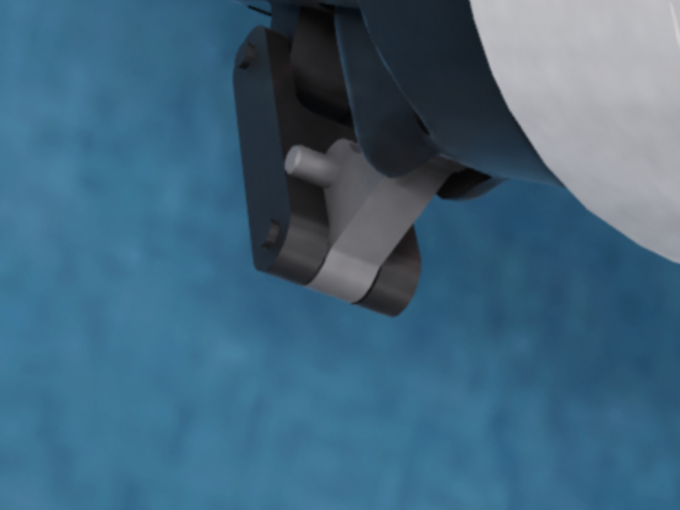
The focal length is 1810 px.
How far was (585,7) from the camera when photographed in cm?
17.1

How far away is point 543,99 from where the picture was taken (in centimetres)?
18.7

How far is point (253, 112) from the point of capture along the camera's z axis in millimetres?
306

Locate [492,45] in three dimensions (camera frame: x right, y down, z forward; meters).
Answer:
(0.016, -0.022, 0.191)

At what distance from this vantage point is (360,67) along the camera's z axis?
27.5 centimetres

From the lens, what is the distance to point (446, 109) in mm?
232

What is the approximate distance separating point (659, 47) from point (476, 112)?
2.51 inches

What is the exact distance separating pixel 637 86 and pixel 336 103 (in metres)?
0.154

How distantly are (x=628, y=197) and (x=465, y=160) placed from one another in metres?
0.066

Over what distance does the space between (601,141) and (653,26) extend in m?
0.023

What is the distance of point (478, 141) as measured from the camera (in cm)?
23.5

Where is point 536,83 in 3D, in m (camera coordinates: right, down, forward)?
(0.020, -0.018, 0.186)

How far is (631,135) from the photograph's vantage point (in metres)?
0.175

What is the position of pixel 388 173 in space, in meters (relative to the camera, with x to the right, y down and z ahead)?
(0.007, -0.012, 0.266)

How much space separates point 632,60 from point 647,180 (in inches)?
0.67

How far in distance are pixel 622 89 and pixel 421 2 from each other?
0.174 feet

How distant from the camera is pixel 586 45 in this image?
0.173 meters

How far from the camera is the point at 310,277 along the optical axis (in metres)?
0.281
